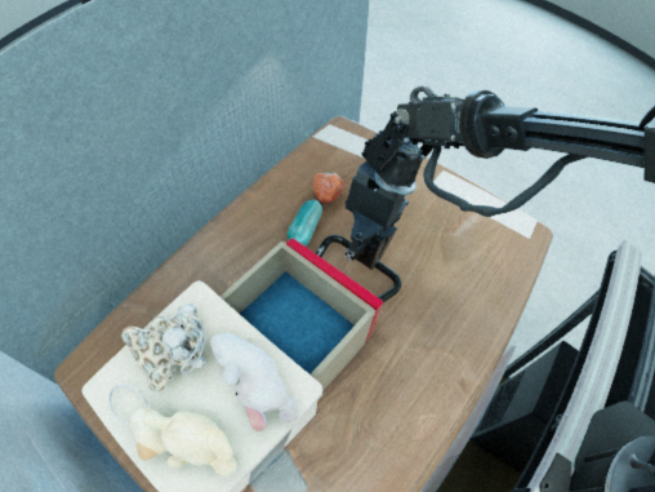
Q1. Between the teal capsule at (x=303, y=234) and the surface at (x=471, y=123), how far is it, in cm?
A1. around 26.4 cm

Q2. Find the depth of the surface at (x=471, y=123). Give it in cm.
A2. around 24.0 cm

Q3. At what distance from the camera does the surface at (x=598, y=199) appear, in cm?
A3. around 149.6 cm

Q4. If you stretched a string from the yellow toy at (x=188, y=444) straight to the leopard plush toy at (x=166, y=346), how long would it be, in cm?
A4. around 7.6 cm

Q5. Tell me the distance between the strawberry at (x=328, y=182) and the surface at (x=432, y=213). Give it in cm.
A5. around 14.8 cm

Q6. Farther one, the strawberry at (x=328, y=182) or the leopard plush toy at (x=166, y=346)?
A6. the strawberry

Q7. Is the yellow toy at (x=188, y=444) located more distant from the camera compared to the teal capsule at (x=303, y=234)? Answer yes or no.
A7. no

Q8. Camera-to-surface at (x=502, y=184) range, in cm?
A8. around 150.1 cm

